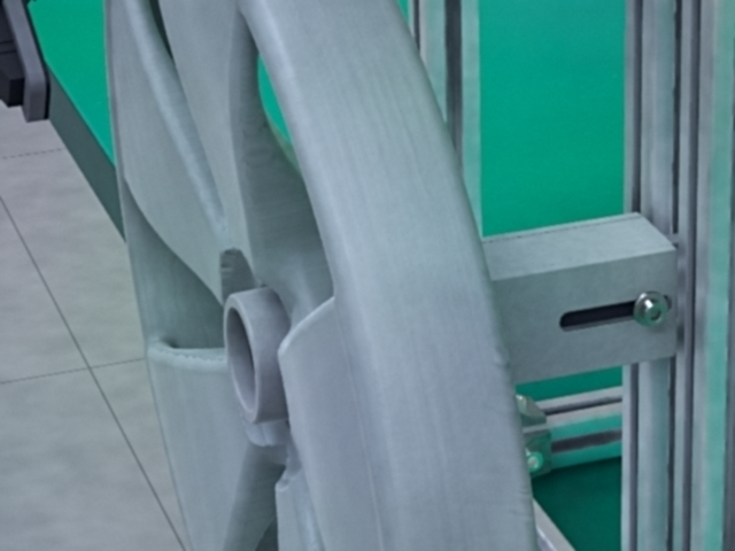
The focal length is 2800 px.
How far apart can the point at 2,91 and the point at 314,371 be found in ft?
0.815

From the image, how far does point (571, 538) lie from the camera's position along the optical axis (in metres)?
1.023

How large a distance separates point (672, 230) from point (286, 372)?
5.88 inches

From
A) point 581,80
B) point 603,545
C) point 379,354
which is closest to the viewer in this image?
point 379,354

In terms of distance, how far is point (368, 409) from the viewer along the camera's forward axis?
639 millimetres

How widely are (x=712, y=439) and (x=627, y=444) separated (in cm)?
6.0

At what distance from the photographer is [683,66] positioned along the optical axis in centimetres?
76.7

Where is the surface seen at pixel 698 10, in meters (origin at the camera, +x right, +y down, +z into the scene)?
(0.090, -0.072, 0.760)

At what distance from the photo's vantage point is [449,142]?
0.651 m

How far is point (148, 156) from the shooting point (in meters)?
0.833

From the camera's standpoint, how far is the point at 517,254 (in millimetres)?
788

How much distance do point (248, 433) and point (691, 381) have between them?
12.9 cm

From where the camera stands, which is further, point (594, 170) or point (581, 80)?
point (581, 80)

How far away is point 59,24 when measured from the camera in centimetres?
155.1

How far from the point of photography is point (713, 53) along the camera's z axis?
74.9cm

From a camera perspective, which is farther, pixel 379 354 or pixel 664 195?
pixel 664 195

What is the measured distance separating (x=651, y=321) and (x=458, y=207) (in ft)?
0.519

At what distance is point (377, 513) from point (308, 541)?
4.22 inches

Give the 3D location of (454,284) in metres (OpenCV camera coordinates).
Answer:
(0.020, 0.002, 0.641)

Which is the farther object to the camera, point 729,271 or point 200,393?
point 200,393

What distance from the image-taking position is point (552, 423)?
1.060 metres

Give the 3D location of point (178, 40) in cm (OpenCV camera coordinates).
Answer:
(-5.0, -6.3, 74.8)

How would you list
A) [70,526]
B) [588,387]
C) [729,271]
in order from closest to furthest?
[729,271], [588,387], [70,526]
